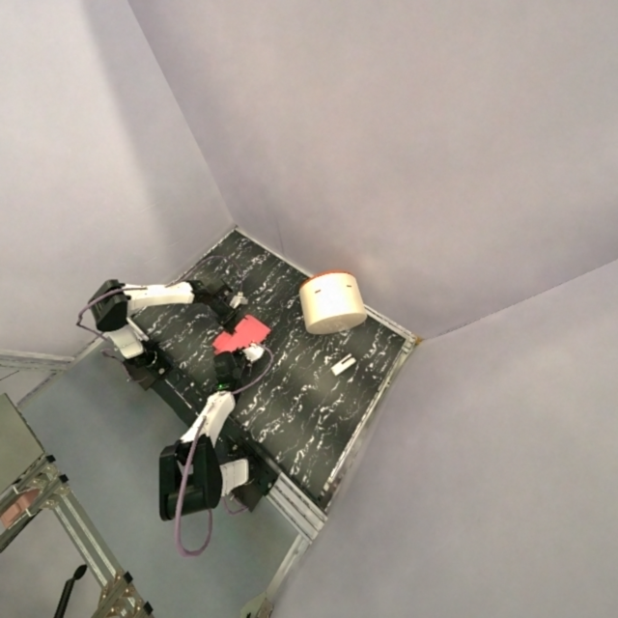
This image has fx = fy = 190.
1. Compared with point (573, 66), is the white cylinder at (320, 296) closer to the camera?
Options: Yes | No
No
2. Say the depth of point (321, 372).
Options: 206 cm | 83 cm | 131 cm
83 cm
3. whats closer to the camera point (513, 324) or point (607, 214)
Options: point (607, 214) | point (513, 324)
point (607, 214)
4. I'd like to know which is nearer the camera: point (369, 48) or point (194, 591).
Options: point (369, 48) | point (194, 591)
point (369, 48)
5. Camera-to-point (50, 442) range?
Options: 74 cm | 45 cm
74 cm
